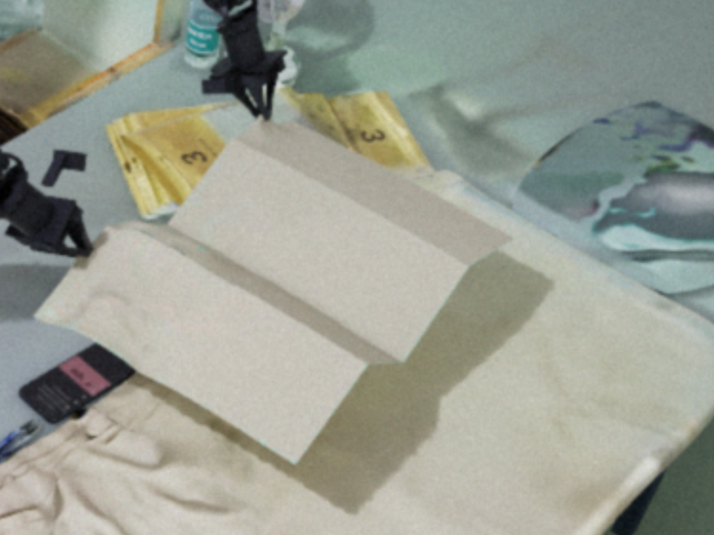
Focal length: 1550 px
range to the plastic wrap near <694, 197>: 2.8 metres
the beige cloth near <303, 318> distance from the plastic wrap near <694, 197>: 1.0 metres
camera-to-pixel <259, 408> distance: 2.0 metres
